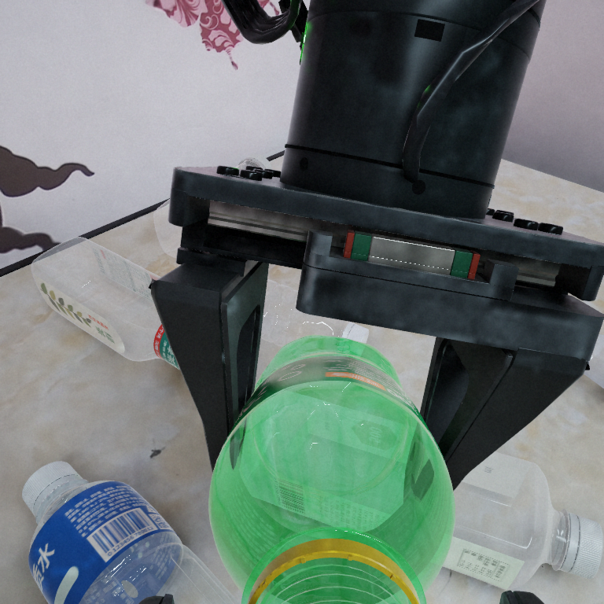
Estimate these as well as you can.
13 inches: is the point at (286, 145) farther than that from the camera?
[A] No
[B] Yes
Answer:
[A] No
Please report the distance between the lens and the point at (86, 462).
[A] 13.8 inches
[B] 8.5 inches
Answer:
[A] 13.8 inches
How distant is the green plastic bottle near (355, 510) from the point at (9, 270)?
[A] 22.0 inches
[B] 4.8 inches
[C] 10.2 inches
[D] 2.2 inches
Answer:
[A] 22.0 inches
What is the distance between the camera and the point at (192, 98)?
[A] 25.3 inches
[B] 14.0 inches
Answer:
[A] 25.3 inches
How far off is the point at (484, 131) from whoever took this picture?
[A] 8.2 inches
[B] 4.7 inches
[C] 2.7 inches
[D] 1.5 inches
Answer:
[B] 4.7 inches
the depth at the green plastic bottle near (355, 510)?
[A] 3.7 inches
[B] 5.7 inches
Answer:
[A] 3.7 inches
